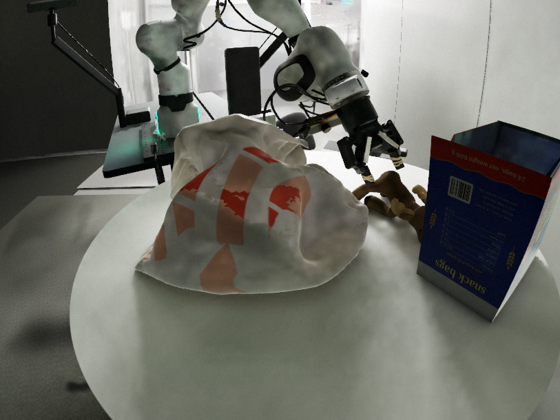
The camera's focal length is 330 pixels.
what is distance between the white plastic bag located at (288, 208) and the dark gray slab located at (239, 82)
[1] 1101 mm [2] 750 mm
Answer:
[2] 750 mm
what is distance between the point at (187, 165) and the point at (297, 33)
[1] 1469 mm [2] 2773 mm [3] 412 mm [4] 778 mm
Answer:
[3] 412 mm
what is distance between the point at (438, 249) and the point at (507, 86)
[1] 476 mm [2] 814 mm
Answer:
[2] 814 mm
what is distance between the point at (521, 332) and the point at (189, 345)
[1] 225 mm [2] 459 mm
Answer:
[2] 459 mm
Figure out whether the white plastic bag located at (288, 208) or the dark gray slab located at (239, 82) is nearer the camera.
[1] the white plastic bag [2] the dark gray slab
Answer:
[1] the white plastic bag
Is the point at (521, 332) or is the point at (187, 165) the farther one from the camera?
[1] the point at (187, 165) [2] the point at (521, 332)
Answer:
[1] the point at (187, 165)
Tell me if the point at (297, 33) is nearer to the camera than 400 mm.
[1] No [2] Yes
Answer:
[1] No
